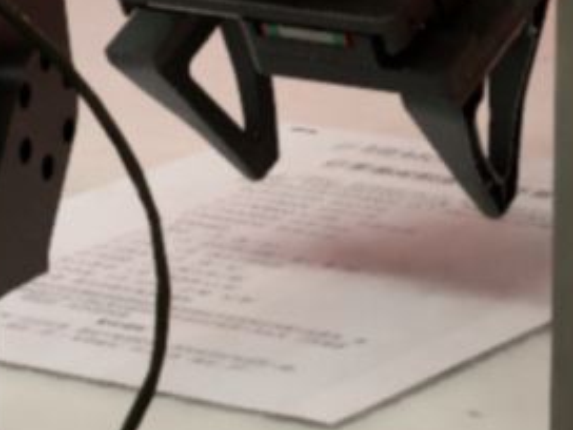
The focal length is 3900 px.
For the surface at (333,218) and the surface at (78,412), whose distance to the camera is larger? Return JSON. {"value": "surface at (333,218)"}
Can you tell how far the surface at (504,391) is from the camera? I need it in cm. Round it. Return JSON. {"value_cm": 110}
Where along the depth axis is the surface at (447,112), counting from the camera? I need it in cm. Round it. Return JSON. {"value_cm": 113}
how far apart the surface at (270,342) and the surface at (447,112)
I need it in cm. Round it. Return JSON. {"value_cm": 8}
